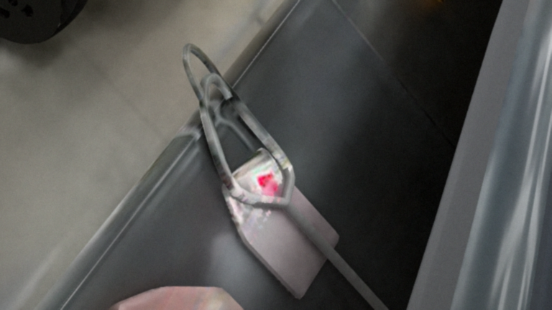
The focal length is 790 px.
* **the spot at (x=96, y=307) camera depth:** 730 mm
* **the spot at (x=342, y=170) camera depth:** 1082 mm
* **the spot at (x=356, y=51) camera depth:** 1233 mm
